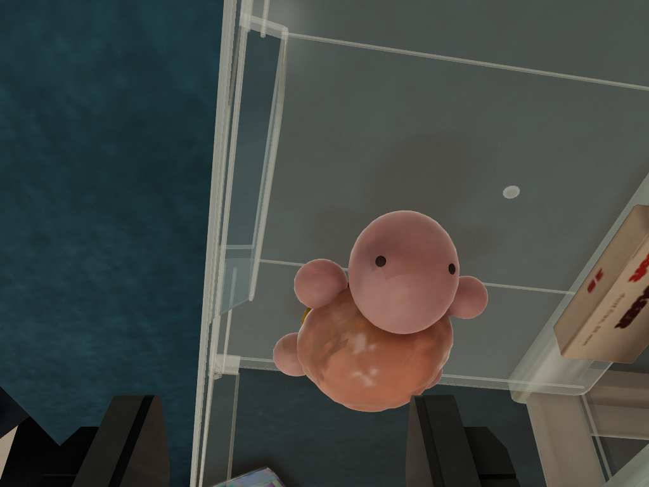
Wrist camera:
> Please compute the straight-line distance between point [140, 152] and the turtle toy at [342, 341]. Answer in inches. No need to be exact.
3 inches
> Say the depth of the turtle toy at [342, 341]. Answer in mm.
193 millimetres
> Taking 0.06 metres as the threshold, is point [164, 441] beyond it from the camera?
yes
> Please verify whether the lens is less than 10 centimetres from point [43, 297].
no
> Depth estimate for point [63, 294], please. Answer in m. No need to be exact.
0.23 metres
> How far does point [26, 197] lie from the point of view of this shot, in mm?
194 millimetres
